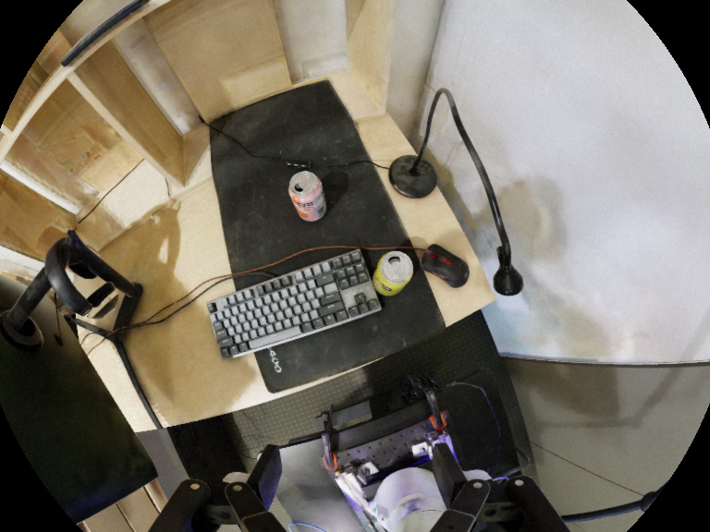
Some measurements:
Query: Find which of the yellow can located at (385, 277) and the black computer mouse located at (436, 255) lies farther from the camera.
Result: black computer mouse
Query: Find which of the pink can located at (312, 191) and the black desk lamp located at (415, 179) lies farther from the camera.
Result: black desk lamp
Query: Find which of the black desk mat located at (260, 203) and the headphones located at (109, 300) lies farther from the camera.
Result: black desk mat
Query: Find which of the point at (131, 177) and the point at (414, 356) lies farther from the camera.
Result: point at (414, 356)
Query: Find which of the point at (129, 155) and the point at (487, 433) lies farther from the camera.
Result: point at (129, 155)
